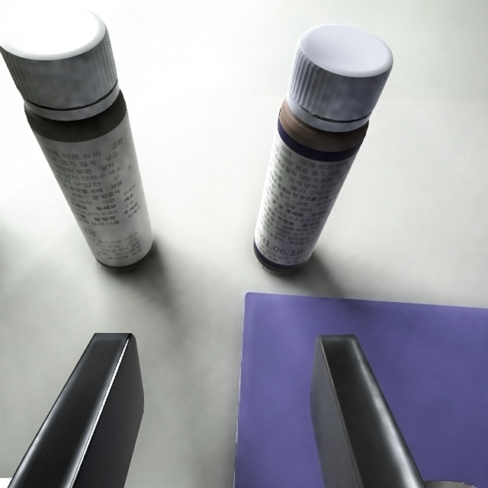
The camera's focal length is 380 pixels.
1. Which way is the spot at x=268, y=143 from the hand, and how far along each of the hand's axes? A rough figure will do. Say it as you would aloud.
right one inch, up one inch, forward five inches
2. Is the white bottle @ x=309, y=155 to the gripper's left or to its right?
right
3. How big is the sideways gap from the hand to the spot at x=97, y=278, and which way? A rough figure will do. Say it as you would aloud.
left two inches
